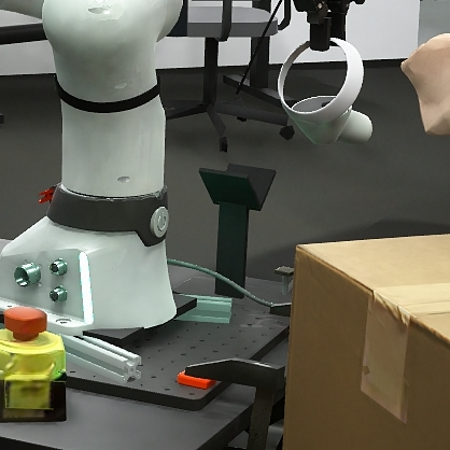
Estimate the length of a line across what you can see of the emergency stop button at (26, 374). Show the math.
True size ≈ 11.1 cm
Edge pixels: (25, 306), (27, 421)
Apparent size = √((27 − 25)² + (421 − 306)²) = 115 px
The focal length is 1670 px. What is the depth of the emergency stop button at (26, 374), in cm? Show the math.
Depth = focal length × true size / apparent size = 1670 × 11.1 / 115 = 161.2 cm
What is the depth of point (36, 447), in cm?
154.6
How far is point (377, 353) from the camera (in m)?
1.32
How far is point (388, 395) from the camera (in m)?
1.30
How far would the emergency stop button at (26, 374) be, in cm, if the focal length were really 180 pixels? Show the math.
Depth = focal length × true size / apparent size = 180 × 11.1 / 115 = 17.4 cm
